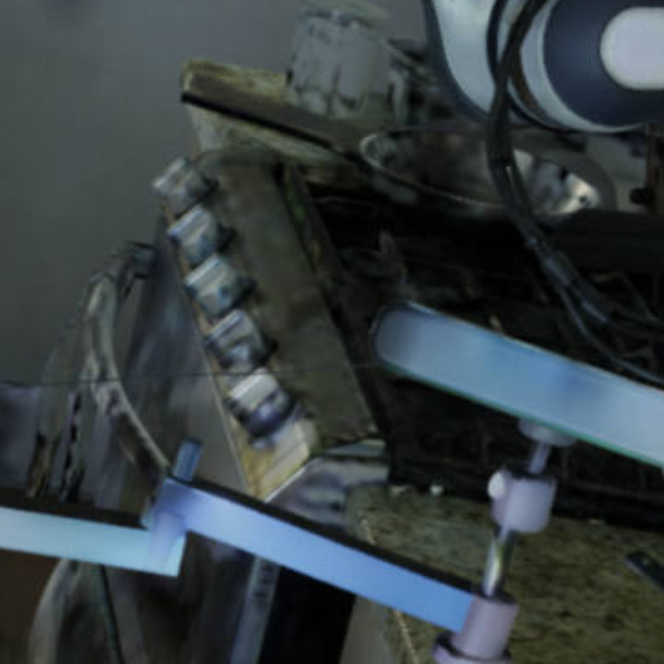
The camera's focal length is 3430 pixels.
Next: the stove knob at (211,289) or the jar at (319,35), which is closer to the camera?
the stove knob
I wonder if the spot at (231,399) is further away from the camera than the spot at (333,176). Reply YES or NO.
NO
Along the viewing direction, how far away is the spot at (423,481)?
7.8 feet
